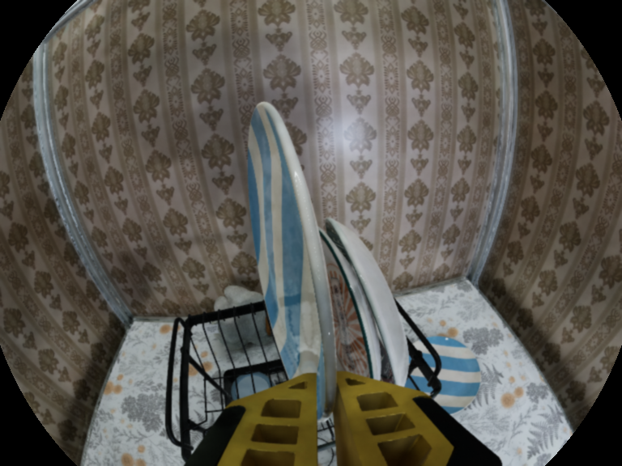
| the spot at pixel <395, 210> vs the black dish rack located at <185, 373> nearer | black dish rack located at <185, 373> |
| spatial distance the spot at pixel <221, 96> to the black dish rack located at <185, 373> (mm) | 443 |
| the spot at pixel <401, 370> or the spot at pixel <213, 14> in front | spot at pixel <401, 370> |
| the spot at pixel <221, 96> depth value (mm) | 348 |
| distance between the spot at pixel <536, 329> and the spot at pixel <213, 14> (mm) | 1042 |
